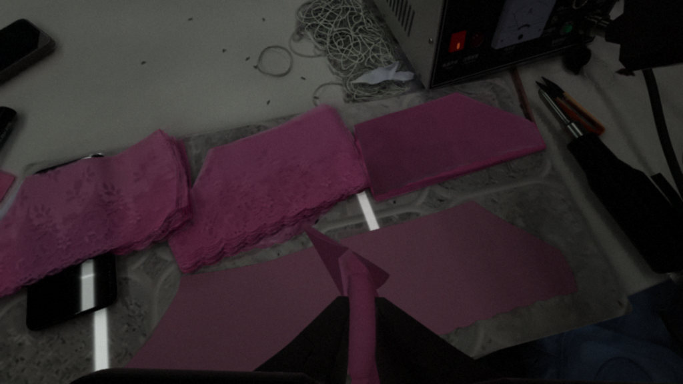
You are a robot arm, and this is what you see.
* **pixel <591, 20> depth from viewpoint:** 35.6 cm
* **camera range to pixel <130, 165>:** 31.7 cm
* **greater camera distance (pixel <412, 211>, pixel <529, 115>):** pixel <529, 115>
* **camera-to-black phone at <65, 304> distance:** 26.6 cm
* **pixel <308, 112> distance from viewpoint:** 35.0 cm
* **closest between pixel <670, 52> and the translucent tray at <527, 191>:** pixel <670, 52>
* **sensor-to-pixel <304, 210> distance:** 30.2 cm
